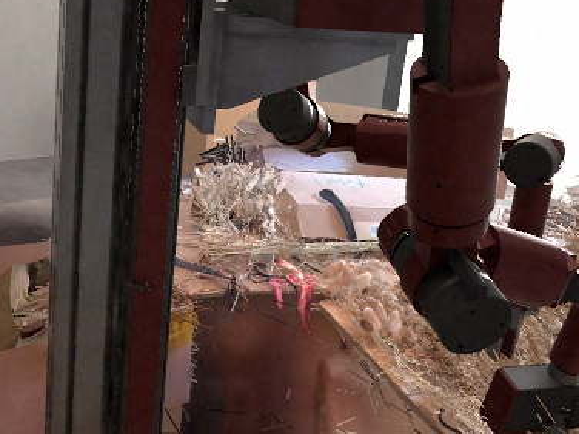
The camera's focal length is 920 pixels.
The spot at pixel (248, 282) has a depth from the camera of 1705 mm.
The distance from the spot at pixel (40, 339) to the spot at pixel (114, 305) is 579 mm.
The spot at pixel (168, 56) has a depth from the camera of 907 mm.
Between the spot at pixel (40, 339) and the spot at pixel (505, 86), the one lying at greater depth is the spot at pixel (40, 339).
